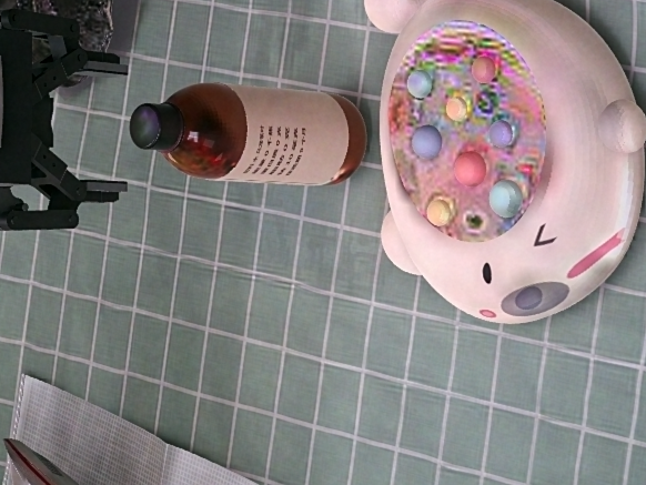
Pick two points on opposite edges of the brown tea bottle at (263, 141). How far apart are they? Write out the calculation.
True size ≈ 6.5 cm
Edge pixels: (260, 183), (269, 87)
Size in pixels = √((269 − 260)² + (183 − 87)²) = 96 px
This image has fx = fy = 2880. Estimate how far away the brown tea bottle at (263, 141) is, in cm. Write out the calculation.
Depth = focal length × true size ÷ size in pixels = 2880 × 6.5 ÷ 96 = 195.0 cm
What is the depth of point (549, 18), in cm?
185.6
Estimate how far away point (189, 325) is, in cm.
211.0
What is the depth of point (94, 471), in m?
2.165
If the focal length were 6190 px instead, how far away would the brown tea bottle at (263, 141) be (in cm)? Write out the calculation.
Depth = focal length × true size ÷ size in pixels = 6190 × 6.5 ÷ 96 = 419.1 cm
